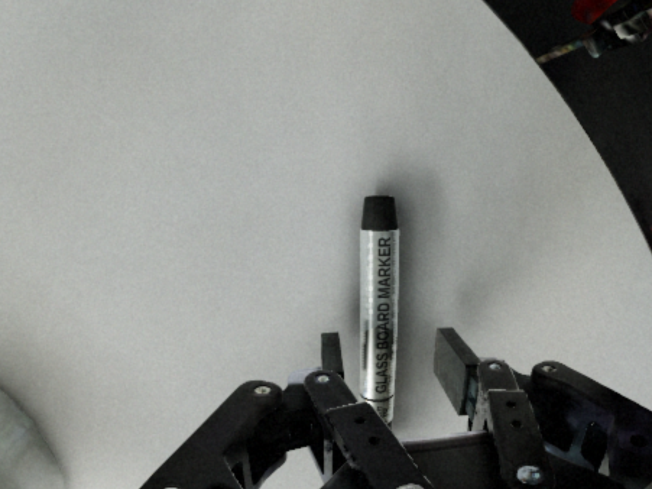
Operator: Is the marker seen at (373, 297) less than 33 cm away from where the picture was taken? Reply YES or NO.
Robot: YES
Operator: Where along the depth axis is pixel (247, 295), counting from the camera? Roughly is fine.
Robot: Around 17 cm
Operator: Can you tell me whether pixel (28, 281) or pixel (607, 346) is closer to the camera?
Robot: Pixel (28, 281)
Operator: quick check: pixel (383, 443) or pixel (285, 35) closer to cam?
Robot: Pixel (383, 443)
Operator: what's the real distance pixel (285, 35) to the marker seen at (373, 297)
Roughly is fine.
Robot: Around 11 cm
Operator: does pixel (273, 460) sit further than 20 cm away from the lens
Reply YES or NO.
Robot: NO
